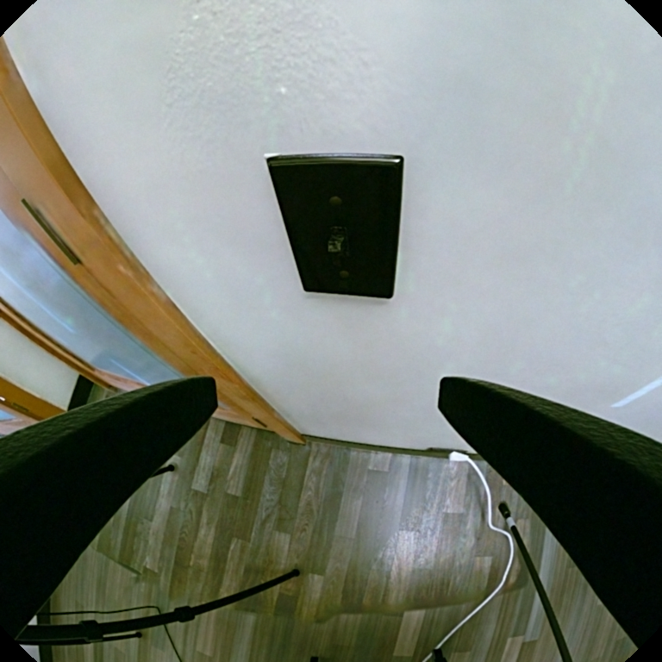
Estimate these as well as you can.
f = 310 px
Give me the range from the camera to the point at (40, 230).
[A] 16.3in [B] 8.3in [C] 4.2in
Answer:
[B]
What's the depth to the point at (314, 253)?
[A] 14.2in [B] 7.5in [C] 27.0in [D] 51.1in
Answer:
[B]
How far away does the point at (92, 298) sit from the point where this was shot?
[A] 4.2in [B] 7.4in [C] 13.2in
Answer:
[C]
